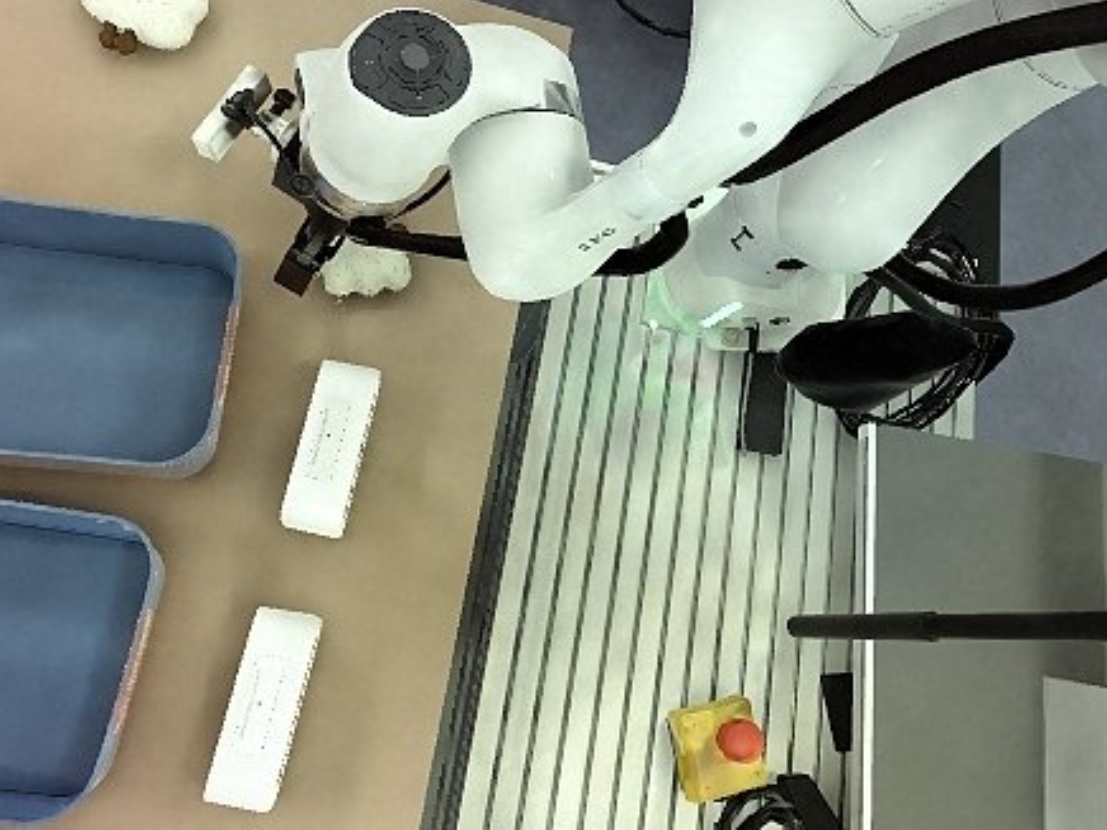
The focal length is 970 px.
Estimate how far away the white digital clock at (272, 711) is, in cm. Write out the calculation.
True span ≈ 4.8 cm
Opposite edges: (231, 699), (296, 718)
Span in the image = √((296 − 231)² + (718 − 699)²) = 68 px
Distance = focal length × true span ÷ span in the image = 970 × 4.8 ÷ 68 = 68.5 cm
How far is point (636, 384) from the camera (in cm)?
108.2
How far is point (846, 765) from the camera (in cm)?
100.8
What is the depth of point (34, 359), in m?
0.789
